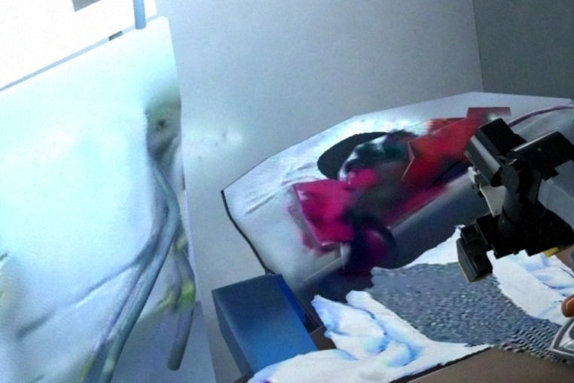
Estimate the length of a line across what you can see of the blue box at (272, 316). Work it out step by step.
Actual span ≈ 13.1 cm
Opposite edges: (223, 337), (299, 306)
Apparent span = √((299 − 223)² + (337 − 306)²) = 82 px
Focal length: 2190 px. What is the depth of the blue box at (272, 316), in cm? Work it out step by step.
Depth = focal length × actual span ÷ apparent span = 2190 × 13.1 ÷ 82 = 349.9 cm
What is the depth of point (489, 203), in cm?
286.7
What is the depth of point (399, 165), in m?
3.887
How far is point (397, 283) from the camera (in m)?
3.482
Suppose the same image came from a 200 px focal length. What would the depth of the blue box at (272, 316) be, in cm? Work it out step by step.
Depth = focal length × actual span ÷ apparent span = 200 × 13.1 ÷ 82 = 32.0 cm
